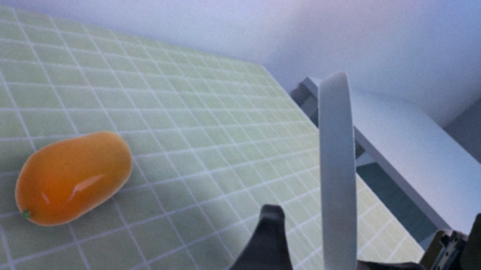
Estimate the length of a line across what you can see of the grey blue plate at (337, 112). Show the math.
True size ≈ 2.4 cm
Opposite edges: (319, 170), (355, 169)
Size in the image = √((355 - 319)² + (170 - 169)²) = 36 px
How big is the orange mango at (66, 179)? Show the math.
True size ≈ 10.1 cm
Opposite edges: (17, 204), (129, 148)
Size in the image = √((129 - 17)² + (204 - 148)²) = 125 px
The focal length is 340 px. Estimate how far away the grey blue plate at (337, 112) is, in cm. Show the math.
Distance from the camera = focal length · true size / size in the image = 340 · 2.4 / 36 = 22.7 cm
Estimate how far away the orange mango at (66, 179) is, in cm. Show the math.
Distance from the camera = focal length · true size / size in the image = 340 · 10.1 / 125 = 27.5 cm
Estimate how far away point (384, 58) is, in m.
1.361
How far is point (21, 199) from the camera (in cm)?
24.5
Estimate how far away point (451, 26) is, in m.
1.517
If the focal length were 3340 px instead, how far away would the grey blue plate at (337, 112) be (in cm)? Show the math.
Distance from the camera = focal length · true size / size in the image = 3340 · 2.4 / 36 = 222.7 cm
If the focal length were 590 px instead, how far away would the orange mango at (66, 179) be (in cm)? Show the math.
Distance from the camera = focal length · true size / size in the image = 590 · 10.1 / 125 = 47.7 cm
